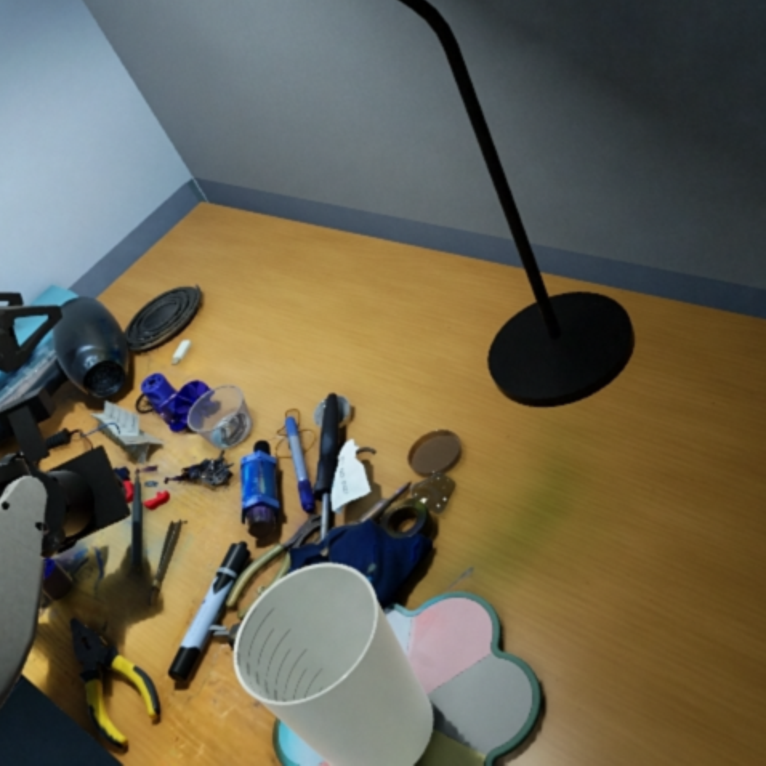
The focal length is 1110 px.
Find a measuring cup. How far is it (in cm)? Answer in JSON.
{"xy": [367, 712], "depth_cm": 72.6}
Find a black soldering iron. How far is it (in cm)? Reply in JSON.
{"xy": [327, 467], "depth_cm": 103.0}
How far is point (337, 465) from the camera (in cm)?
103.7
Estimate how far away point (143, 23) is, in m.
1.370
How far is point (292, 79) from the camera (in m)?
1.237
